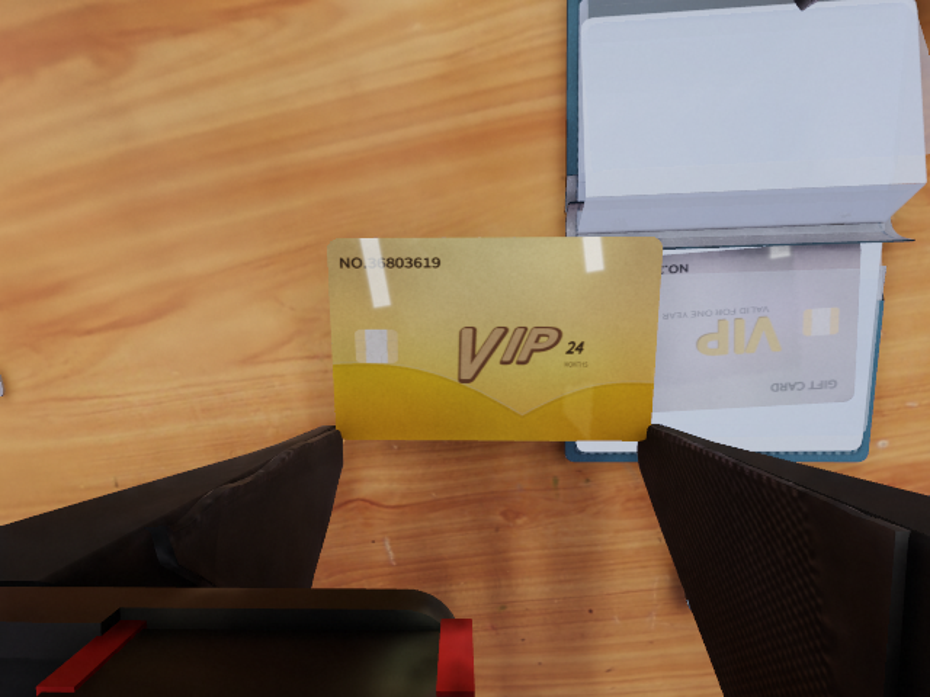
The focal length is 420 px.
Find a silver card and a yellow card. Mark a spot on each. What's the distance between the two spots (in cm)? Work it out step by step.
Silver card: at (782, 259), depth ~ 13.7 cm
Yellow card: at (586, 350), depth ~ 11.0 cm
Difference across the image ~ 7.8 cm
Depth difference = 13.7 - 11.0 = 2.7 cm
Total distance = sqrt(difference across the image**2 + depth difference**2) = sqrt(7.8**2 + 2.7**2) = 8.3 cm
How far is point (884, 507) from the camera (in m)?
0.06
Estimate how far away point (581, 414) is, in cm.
11.3
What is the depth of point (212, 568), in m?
0.06
